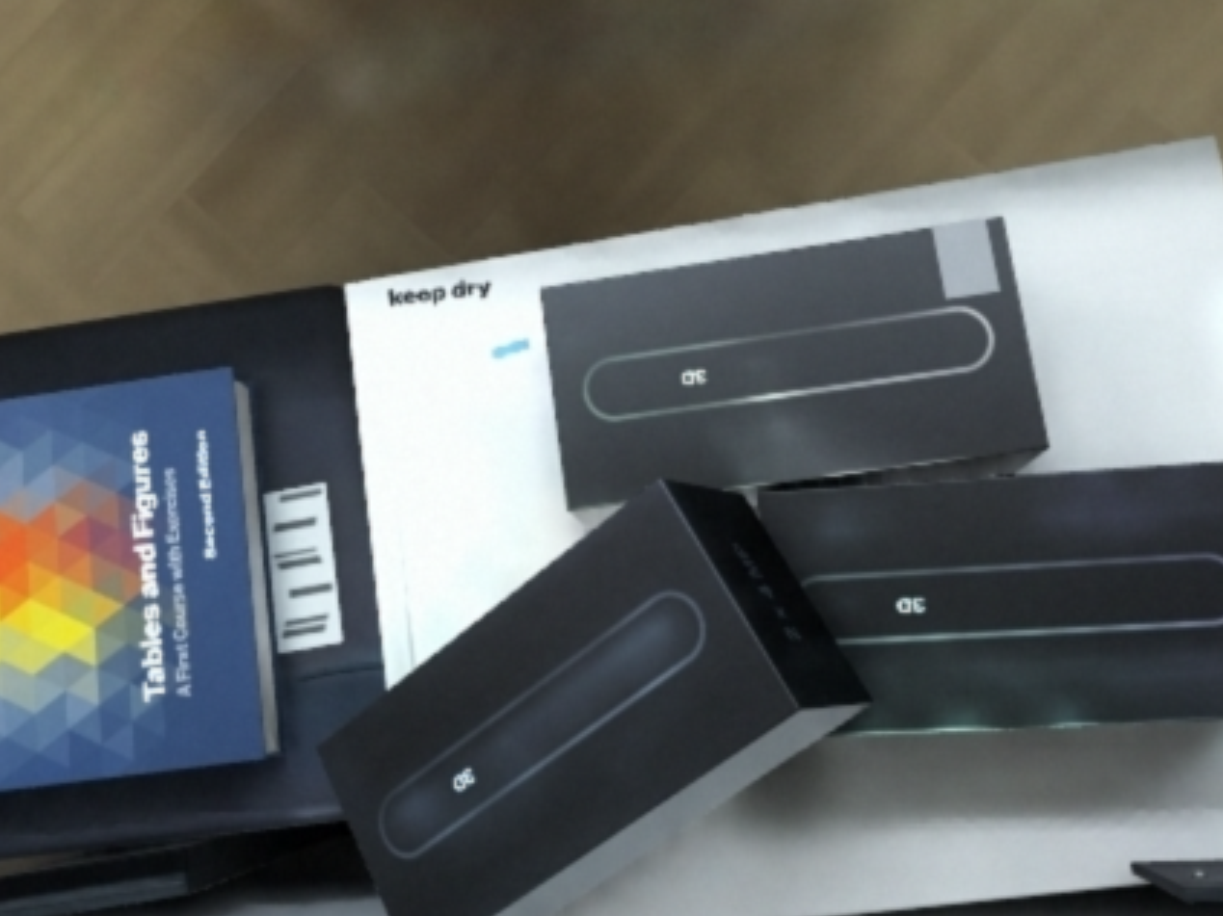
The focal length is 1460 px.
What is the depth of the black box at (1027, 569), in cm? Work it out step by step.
Actual size ≈ 10.0 cm
Edges: (1021, 474), (1038, 727)
Size in pixels = √((1038 - 1021)² + (727 - 474)²) = 254 px
Depth = focal length · actual size / size in pixels = 1460 · 10.0 / 254 = 57.5 cm
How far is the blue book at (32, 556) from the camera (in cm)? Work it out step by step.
Actual size ≈ 20.2 cm
Edges: (13, 399), (60, 782)
Size in pixels = √((60 - 13)² + (782 - 399)²) = 386 px
Depth = focal length · actual size / size in pixels = 1460 · 20.2 / 386 = 76.4 cm
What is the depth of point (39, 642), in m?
0.76
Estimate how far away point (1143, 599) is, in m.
0.58
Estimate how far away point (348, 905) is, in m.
0.82
